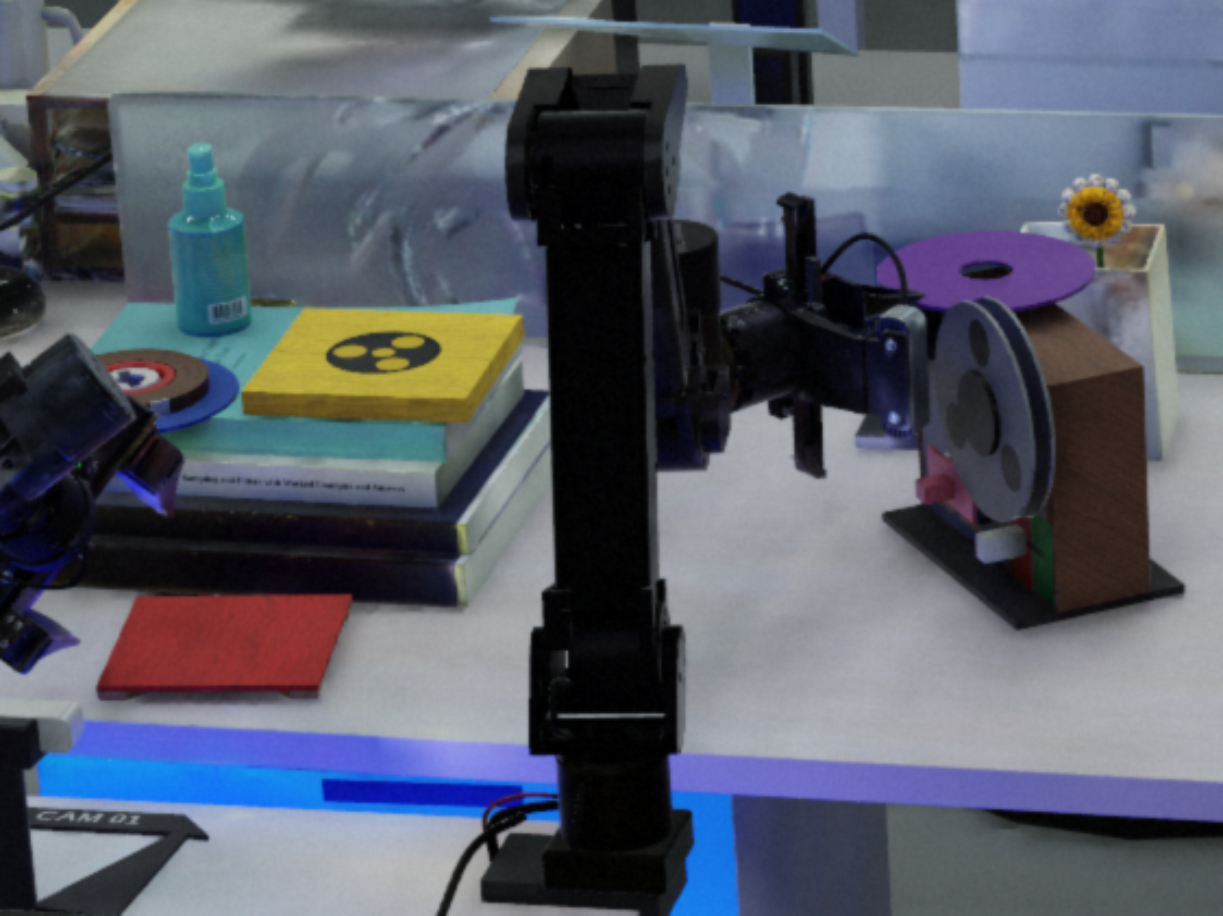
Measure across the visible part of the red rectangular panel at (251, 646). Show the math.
Physical size ≈ 13.0 cm
Edge pixels: (113, 648), (334, 645)
Size in the image = √((334 - 113)² + (648 - 645)²) = 221 px
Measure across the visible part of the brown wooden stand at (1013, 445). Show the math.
Physical size ≈ 19.7 cm
Edge pixels: (985, 298), (1047, 624)
Size in the image = √((1047 - 985)² + (624 - 298)²) = 332 px
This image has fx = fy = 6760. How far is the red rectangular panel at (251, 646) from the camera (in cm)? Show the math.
Distance from the camera = focal length · physical size / size in the image = 6760 · 13.0 / 221 = 397.6 cm
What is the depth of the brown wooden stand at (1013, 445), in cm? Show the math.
Distance from the camera = focal length · physical size / size in the image = 6760 · 19.7 / 332 = 401.1 cm
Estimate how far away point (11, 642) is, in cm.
383.0
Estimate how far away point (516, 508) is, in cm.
410.5
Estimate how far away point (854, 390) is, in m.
3.88
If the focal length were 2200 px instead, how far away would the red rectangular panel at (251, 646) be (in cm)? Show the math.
Distance from the camera = focal length · physical size / size in the image = 2200 · 13.0 / 221 = 129.4 cm
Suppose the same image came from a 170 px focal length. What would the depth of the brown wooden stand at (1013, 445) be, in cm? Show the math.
Distance from the camera = focal length · physical size / size in the image = 170 · 19.7 / 332 = 10.1 cm
